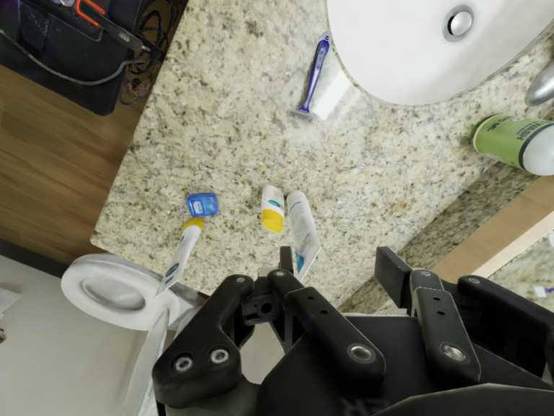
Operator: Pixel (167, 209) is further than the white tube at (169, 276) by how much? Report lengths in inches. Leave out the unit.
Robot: 4.0
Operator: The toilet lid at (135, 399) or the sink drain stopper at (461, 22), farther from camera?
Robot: toilet lid
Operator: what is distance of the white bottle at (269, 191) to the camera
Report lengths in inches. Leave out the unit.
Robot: 17.1
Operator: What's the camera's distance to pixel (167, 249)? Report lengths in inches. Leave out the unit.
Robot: 20.6
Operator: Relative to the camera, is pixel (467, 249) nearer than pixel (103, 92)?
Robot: yep
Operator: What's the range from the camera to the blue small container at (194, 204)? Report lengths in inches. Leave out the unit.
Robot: 18.0
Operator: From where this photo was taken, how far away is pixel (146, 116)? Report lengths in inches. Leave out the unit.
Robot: 15.9
